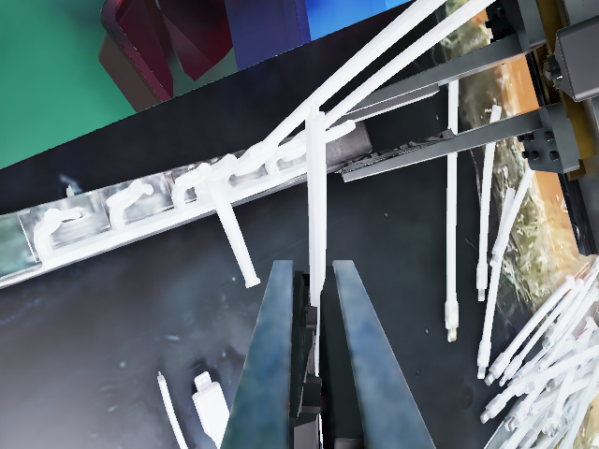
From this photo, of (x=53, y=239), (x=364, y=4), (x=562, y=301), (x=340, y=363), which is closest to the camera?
(x=340, y=363)

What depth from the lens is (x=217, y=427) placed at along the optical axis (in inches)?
7.40

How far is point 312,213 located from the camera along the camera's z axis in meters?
0.076

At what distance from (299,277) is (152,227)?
0.084 m

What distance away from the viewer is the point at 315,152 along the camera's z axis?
0.072 meters

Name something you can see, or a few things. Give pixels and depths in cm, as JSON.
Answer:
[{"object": "white cable", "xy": [484, 359], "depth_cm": 30.2}]

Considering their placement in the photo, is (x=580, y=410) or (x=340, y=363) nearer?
(x=340, y=363)

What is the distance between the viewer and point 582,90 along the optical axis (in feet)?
0.510

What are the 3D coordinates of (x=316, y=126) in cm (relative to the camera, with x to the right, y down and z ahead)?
(0.2, -1.4, 7.0)

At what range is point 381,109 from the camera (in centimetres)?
20.0

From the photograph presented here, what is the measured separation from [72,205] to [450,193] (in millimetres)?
208

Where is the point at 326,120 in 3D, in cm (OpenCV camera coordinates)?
(0.9, -3.7, 17.1)

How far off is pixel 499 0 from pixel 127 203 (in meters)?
0.166

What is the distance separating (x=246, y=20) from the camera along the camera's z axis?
0.627 metres

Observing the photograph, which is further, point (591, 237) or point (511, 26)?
point (591, 237)

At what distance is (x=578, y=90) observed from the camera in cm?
15.6

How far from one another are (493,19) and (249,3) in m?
0.475

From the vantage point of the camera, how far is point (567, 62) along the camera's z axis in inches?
6.12
